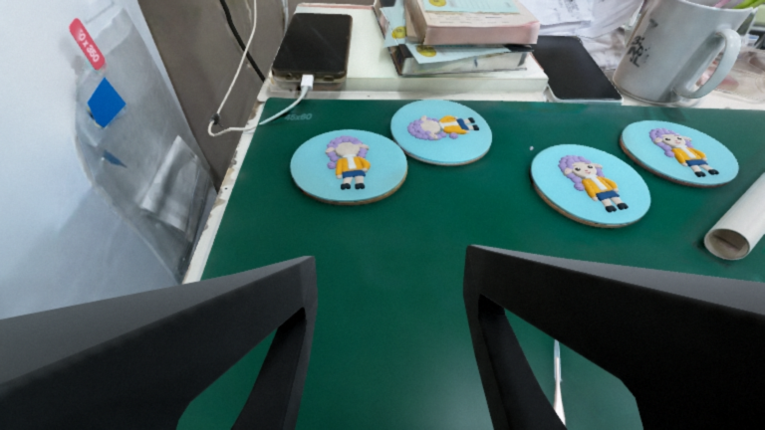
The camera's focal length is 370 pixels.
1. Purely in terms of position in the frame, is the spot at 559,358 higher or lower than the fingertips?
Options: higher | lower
lower
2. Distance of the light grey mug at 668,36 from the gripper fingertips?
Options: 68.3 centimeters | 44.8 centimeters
44.8 centimeters
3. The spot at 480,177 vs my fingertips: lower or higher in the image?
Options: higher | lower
higher
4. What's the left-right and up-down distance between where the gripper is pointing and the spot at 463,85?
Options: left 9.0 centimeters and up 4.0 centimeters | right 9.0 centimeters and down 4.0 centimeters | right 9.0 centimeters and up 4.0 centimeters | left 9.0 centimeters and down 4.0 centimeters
right 9.0 centimeters and up 4.0 centimeters
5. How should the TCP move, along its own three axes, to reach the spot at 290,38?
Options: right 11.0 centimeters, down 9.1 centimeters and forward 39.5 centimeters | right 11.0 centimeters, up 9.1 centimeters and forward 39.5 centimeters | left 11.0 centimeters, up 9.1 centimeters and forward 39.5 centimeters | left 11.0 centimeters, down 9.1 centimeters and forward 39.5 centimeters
left 11.0 centimeters, up 9.1 centimeters and forward 39.5 centimeters
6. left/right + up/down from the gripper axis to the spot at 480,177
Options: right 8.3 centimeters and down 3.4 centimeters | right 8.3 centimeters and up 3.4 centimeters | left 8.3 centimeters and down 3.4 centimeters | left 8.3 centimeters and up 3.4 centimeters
right 8.3 centimeters and down 3.4 centimeters
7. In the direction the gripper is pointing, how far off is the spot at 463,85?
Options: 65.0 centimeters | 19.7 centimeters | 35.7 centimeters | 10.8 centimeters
35.7 centimeters
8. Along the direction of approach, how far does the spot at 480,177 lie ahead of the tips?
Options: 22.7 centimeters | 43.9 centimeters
22.7 centimeters
